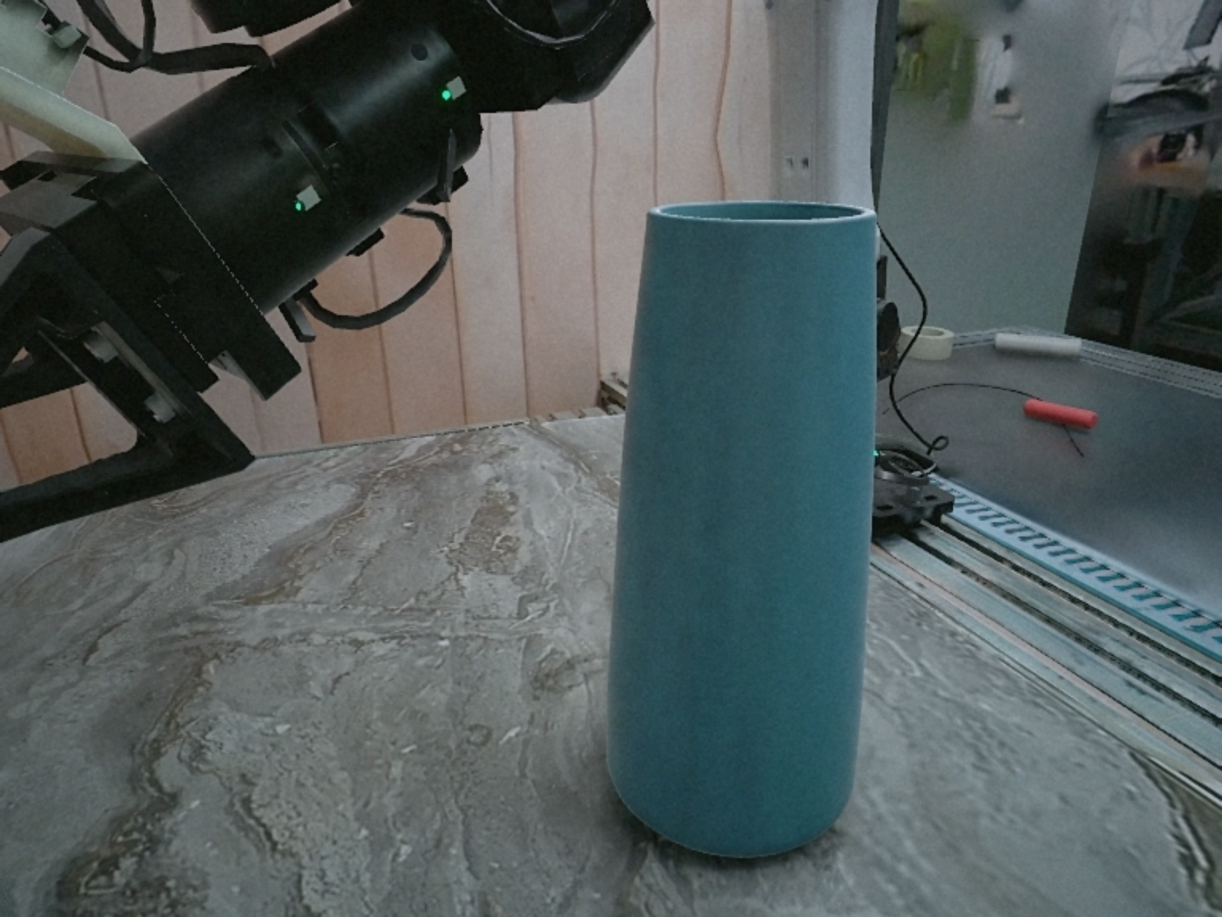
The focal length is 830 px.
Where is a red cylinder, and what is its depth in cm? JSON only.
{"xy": [1074, 417], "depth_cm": 69.6}
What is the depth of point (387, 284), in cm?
76.3
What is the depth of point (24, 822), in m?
0.311
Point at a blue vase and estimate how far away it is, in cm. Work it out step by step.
Location: (719, 550)
Opposite edges: (617, 521), (869, 535)
Apparent size = √((869 - 617)² + (535 - 521)²) = 252 px
Actual size ≈ 8.1 cm
Distance = focal length × actual size / apparent size = 830 × 8.1 / 252 = 26.7 cm
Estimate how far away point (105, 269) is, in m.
0.173
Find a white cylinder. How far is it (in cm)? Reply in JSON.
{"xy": [1041, 343], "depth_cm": 92.0}
